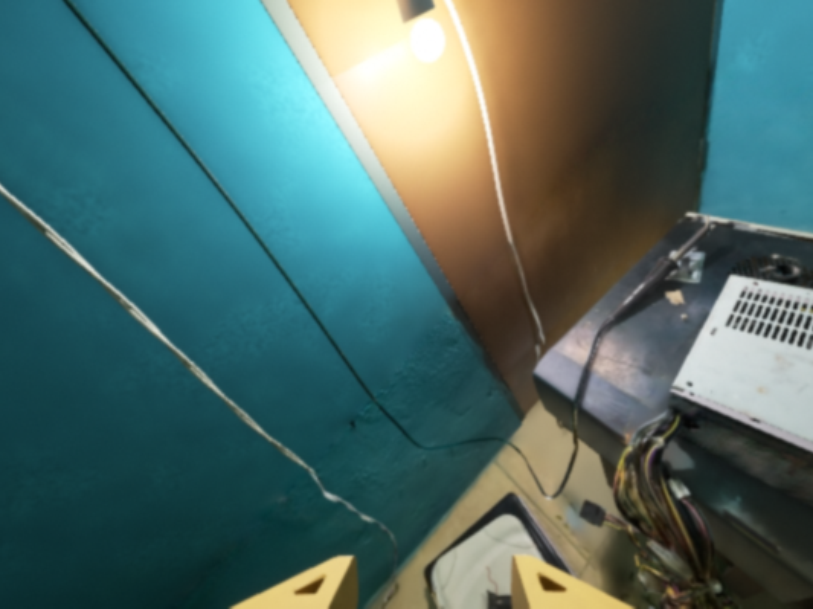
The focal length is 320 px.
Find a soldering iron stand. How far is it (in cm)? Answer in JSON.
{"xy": [696, 258], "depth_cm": 44.4}
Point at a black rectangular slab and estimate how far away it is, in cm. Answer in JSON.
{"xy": [516, 507], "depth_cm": 67.0}
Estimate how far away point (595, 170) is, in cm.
63.8
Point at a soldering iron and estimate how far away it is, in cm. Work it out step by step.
Pixel: (658, 273)
Edges: (613, 321), (707, 226)
Apparent size = √((707 - 613)² + (321 - 226)²) = 134 px
True size ≈ 17.7 cm
Distance from the camera = focal length · true size / apparent size = 320 · 17.7 / 134 = 42.3 cm
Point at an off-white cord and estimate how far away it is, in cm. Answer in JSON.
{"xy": [16, 202], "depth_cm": 21.9}
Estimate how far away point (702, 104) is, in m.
0.787
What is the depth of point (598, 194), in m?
0.673
